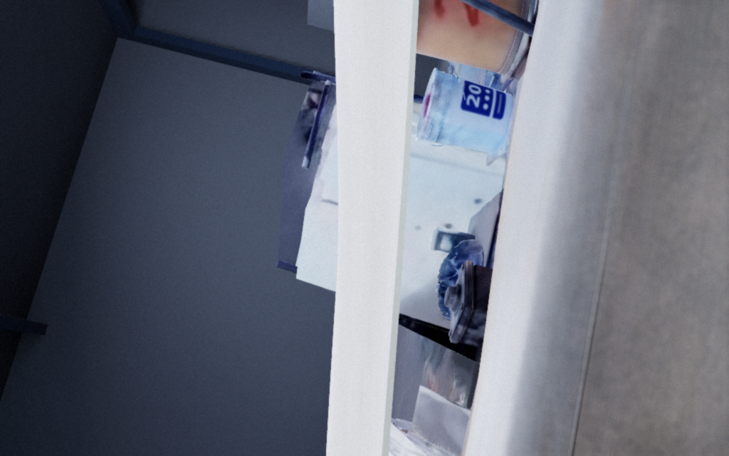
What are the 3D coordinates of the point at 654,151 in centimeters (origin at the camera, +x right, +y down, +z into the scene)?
(12.4, -3.3, 31.1)

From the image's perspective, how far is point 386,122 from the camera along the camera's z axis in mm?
128

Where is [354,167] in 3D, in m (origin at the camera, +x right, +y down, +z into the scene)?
(-0.002, -0.016, 0.186)

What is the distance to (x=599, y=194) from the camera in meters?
0.392

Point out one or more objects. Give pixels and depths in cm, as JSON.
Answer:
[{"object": "long thin rod", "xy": [495, 8], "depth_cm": 153.1}]

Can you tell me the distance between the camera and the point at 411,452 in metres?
1.659

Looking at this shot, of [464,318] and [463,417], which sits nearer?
[464,318]

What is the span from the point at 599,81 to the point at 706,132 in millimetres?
196

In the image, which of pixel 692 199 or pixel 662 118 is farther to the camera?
pixel 662 118

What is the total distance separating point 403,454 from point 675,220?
60.71 inches

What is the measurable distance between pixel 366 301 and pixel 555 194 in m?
0.394

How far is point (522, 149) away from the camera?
686mm

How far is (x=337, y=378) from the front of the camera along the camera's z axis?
0.226 m

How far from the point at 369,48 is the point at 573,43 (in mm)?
454

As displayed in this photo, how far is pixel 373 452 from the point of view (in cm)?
11.4

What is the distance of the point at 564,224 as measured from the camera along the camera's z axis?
1.541ft

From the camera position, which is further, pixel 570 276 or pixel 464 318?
pixel 464 318

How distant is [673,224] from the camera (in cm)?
27.4
